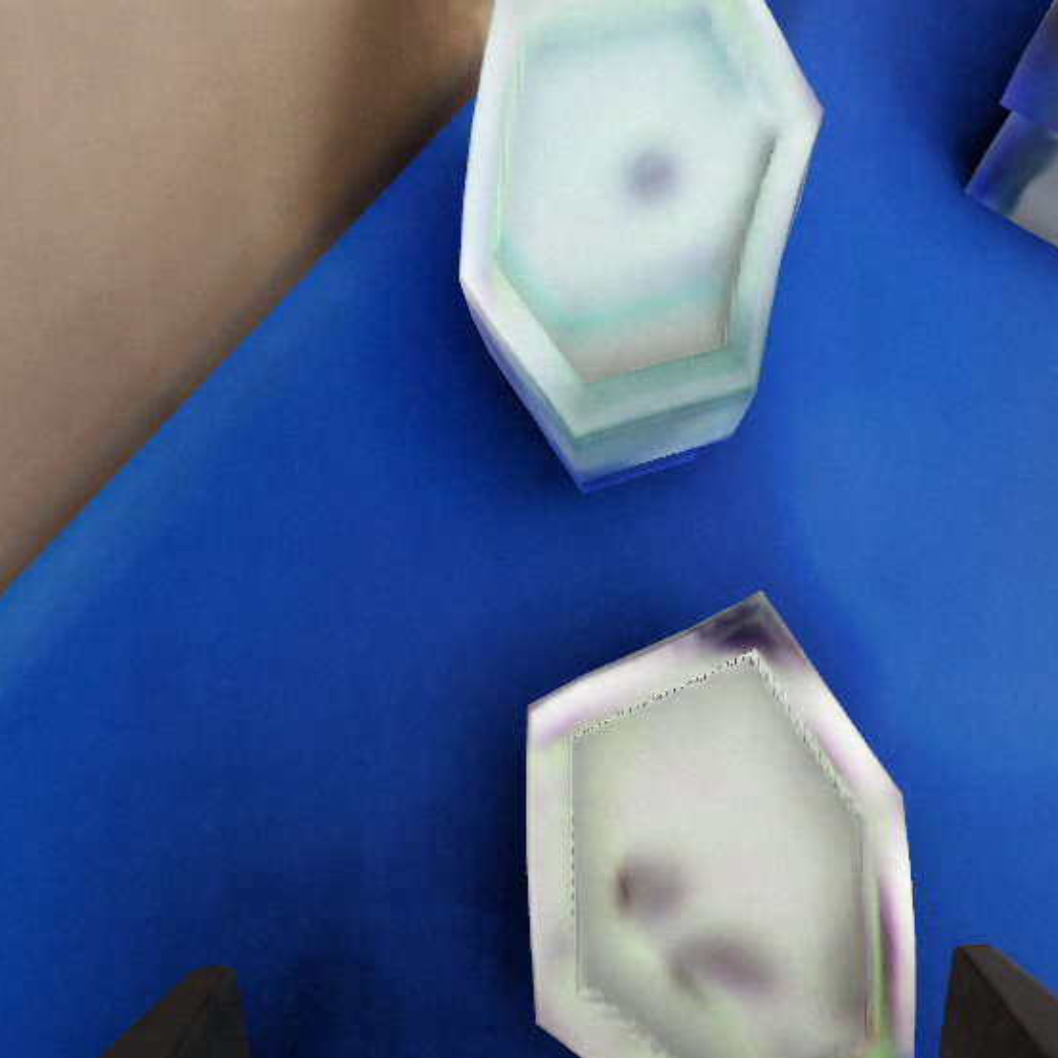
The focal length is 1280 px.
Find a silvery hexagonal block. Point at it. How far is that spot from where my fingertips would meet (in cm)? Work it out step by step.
Where the fingertips would meet: at (595, 1012), depth ≈ 10.6 cm
Silvery hexagonal block: at (747, 825), depth ≈ 12.1 cm
Ahead = object depth - fingertip depth = 12.1 - 10.6 = 1.5 cm
Right of the fingertips ≈ 1.5 cm
Down from the fingertips ≈ -1.2 cm
Straight-line distance = sqrt(ahead^2 + right^2 + down^2) = sqrt(1.5^2 + 1.5^2 + (-1.2)^2) = 2.4 cm
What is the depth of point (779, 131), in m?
0.132
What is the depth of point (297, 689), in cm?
17.4
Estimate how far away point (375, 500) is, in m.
0.178
